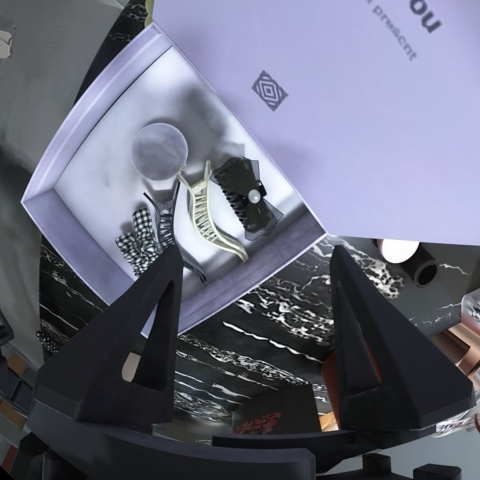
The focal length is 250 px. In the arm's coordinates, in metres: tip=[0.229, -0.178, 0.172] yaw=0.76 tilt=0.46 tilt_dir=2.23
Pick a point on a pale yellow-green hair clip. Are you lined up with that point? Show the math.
Pale yellow-green hair clip: at (230, 245)
Going straight down, the gripper lands at: (254, 193)
Gap right in the picture ≈ -0.025 m
Gap up in the picture ≈ -0.058 m
Picture right, in the arm's axes = (cos(yaw), sin(yaw)) = (cos(0.76), sin(0.76)) = (0.725, 0.689)
Picture up, in the arm's axes = (-sin(yaw), cos(yaw)) = (-0.689, 0.725)
Move = gap right · picture right + gap up · picture up = -0.025 · (0.725, 0.689) + (-0.058) · (-0.689, 0.725) = (0.022, -0.059) m
New position = tip + move = (0.229, -0.178) + (0.022, -0.059) = (0.251, -0.237) m
Length of the move = √(0.022² + (-0.059)²) = 0.063 m
Lined up (within 0.02 m)? 0.063 ≥ 0.02, so no
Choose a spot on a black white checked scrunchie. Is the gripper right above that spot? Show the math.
Black white checked scrunchie: at (147, 254)
Going straight down, the gripper lands at: (254, 193)
Gap right in the picture ≈ -0.111 m
Gap up in the picture ≈ -0.064 m
Picture right, in the arm's axes = (cos(yaw), sin(yaw)) = (cos(0.76), sin(0.76)) = (0.725, 0.689)
Picture up, in the arm's axes = (-sin(yaw), cos(yaw)) = (-0.689, 0.725)
Move = gap right · picture right + gap up · picture up = -0.111 · (0.725, 0.689) + (-0.064) · (-0.689, 0.725) = (-0.036, -0.123) m
New position = tip + move = (0.229, -0.178) + (-0.036, -0.123) = (0.193, -0.301) m
Length of the move = √((-0.036)² + (-0.123)²) = 0.128 m
Lined up (within 0.02 m)? 0.128 ≥ 0.02, so no
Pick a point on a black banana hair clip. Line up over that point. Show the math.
Black banana hair clip: at (163, 206)
Going straight down, the gripper lands at: (254, 193)
Gap right in the picture ≈ -0.085 m
Gap up in the picture ≈ -0.014 m
Picture right, in the arm's axes = (cos(yaw), sin(yaw)) = (cos(0.76), sin(0.76)) = (0.725, 0.689)
Picture up, in the arm's axes = (-sin(yaw), cos(yaw)) = (-0.689, 0.725)
Move = gap right · picture right + gap up · picture up = -0.085 · (0.725, 0.689) + (-0.014) · (-0.689, 0.725) = (-0.052, -0.069) m
New position = tip + move = (0.229, -0.178) + (-0.052, -0.069) = (0.177, -0.247) m
Length of the move = √((-0.052)² + (-0.069)²) = 0.086 m
Lined up to begin with (within 0.02 m)? 0.086 ≥ 0.02, so no
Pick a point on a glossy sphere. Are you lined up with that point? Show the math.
Glossy sphere: at (164, 151)
Going straight down, the gripper lands at: (254, 193)
Gap right in the picture ≈ -0.073 m
Gap up in the picture ≈ 0.038 m
Picture right, in the arm's axes = (cos(yaw), sin(yaw)) = (cos(0.76), sin(0.76)) = (0.725, 0.689)
Picture up, in the arm's axes = (-sin(yaw), cos(yaw)) = (-0.689, 0.725)
Move = gap right · picture right + gap up · picture up = -0.073 · (0.725, 0.689) + 0.038 · (-0.689, 0.725) = (-0.079, -0.023) m
New position = tip + move = (0.229, -0.178) + (-0.079, -0.023) = (0.150, -0.201) m
Length of the move = √((-0.079)² + (-0.023)²) = 0.082 m
Lined up (within 0.02 m)? 0.082 ≥ 0.02, so no
